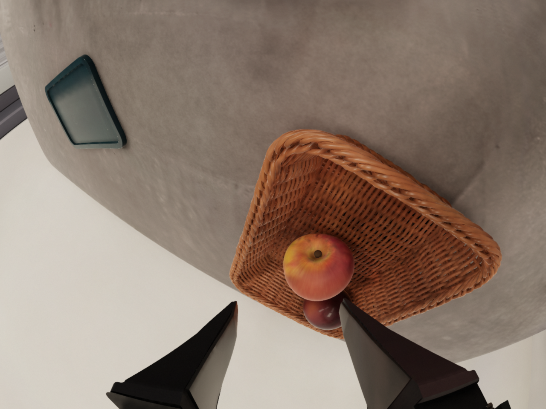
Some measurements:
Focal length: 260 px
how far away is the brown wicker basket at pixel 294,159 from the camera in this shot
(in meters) about 0.180 m
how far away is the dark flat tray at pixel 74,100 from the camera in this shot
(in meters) about 0.340 m
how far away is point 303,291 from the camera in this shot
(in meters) about 0.231 m
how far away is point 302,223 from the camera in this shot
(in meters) about 0.281 m
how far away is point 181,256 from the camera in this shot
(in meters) about 0.586 m
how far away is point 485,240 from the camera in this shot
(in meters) about 0.129 m
